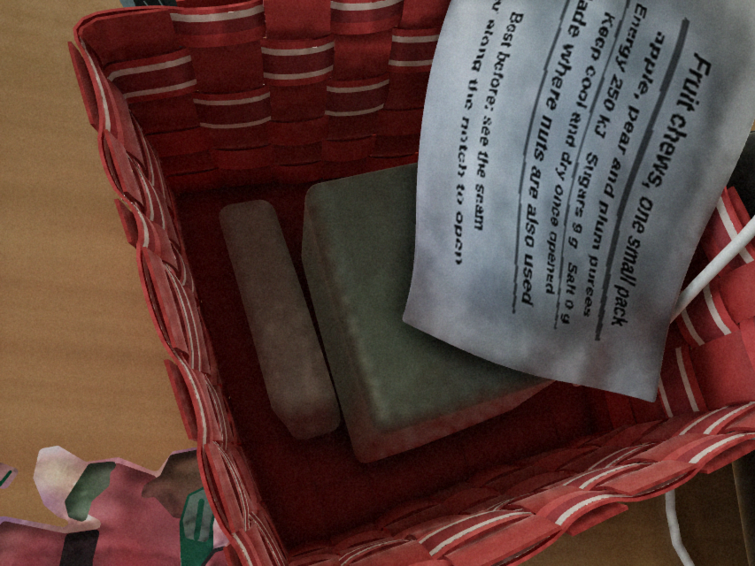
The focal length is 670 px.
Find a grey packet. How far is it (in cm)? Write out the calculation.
Position in the image: (584, 187)
Edge pixels: (420, 134), (718, 201)
Size in pixels = sqrt((718 - 420)**2 + (201 - 134)**2) = 305 px
Actual size ~ 7.5 cm
Distance = focal length * actual size / size in pixels = 670 * 7.5 / 305 = 16.5 cm
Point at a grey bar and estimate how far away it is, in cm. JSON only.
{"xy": [301, 412], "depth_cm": 16.0}
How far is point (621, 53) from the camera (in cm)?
15.9
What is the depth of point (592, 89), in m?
0.159
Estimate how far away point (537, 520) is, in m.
0.131
